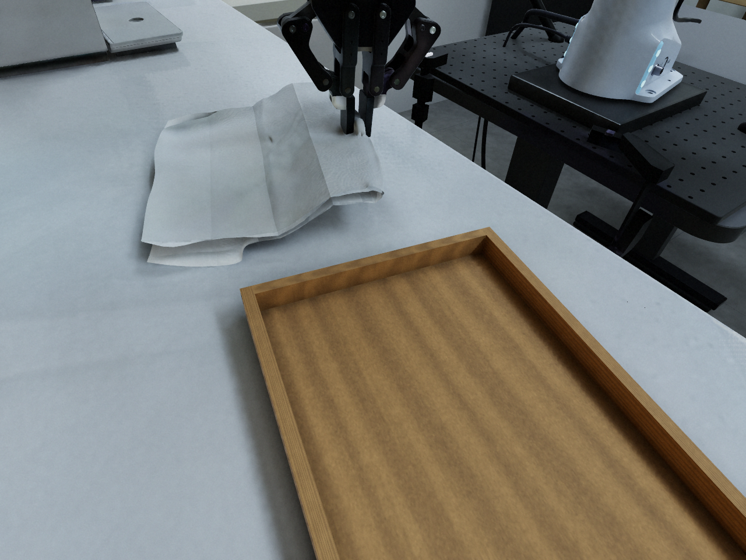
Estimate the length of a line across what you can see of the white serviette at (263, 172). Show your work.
Physical size ≈ 19.3 cm
Opposite edges: (146, 208), (371, 140)
Size in the image = √((371 - 146)² + (208 - 140)²) = 235 px
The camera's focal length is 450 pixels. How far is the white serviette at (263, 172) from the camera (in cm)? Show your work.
Depth = focal length × physical size / size in the image = 450 × 19.3 / 235 = 37.0 cm
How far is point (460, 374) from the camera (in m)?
0.270
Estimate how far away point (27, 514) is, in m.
0.213
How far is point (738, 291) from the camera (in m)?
1.589
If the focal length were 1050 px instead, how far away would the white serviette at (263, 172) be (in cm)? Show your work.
Depth = focal length × physical size / size in the image = 1050 × 19.3 / 235 = 86.2 cm
